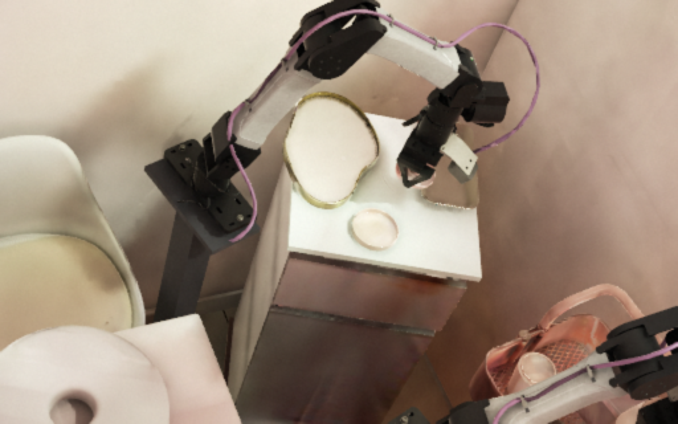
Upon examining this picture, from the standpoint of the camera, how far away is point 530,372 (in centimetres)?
193.3

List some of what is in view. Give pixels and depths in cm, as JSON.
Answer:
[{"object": "pink trolley cart", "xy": [503, 363], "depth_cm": 203.6}, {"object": "gold rimmed mirror tray", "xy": [321, 176], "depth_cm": 196.8}]

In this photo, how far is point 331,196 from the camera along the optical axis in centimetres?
194.4

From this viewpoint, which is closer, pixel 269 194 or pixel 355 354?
pixel 355 354

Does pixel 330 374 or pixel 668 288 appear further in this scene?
pixel 330 374

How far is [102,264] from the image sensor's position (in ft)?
6.710

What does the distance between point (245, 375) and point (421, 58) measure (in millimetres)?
906

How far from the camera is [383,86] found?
226.3cm

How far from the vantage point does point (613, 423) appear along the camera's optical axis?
192.5 cm

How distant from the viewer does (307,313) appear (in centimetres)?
205.7

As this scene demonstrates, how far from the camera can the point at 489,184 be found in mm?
2424

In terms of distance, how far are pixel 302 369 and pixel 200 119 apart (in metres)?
0.558

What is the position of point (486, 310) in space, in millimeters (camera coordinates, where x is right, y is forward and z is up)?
(353, 2529, -236)

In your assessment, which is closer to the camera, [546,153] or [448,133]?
[448,133]

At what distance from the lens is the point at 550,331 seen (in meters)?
2.029

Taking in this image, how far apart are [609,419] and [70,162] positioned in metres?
1.095

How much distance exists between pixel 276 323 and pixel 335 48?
70.0cm

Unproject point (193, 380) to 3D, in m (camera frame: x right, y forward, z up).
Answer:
(-0.245, 1.788, -0.285)
